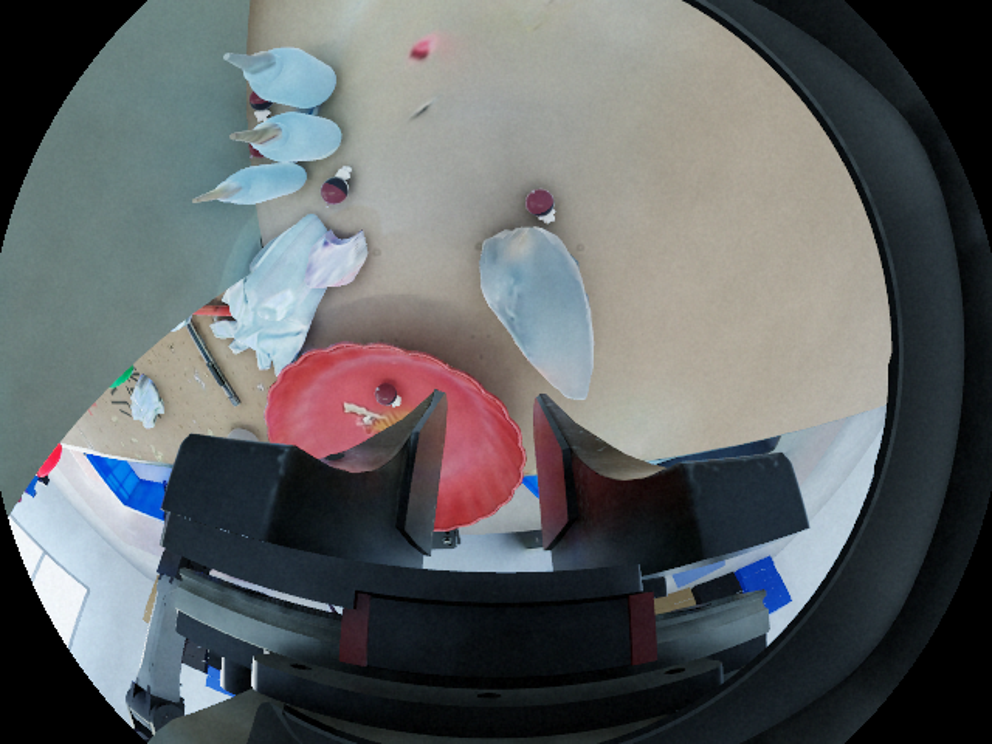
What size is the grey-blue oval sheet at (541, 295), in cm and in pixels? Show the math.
True size ~ 12.0 cm
Opposite edges: (497, 234), (593, 367)
Size in pixels = sqrt((593 - 497)**2 + (367 - 234)**2) = 164 px
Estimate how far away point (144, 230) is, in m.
0.111
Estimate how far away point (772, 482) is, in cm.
3.4
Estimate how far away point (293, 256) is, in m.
0.218
